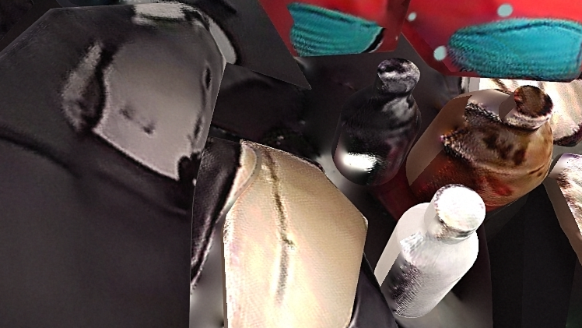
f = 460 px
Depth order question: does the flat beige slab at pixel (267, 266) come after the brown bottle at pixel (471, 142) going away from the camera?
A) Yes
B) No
B) No
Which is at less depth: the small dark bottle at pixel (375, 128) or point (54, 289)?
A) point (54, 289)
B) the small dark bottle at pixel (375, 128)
A) point (54, 289)
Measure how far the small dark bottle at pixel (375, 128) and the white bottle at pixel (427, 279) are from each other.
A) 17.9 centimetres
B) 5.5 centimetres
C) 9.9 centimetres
C) 9.9 centimetres
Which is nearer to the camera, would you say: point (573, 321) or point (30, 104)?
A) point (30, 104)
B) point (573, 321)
A) point (30, 104)
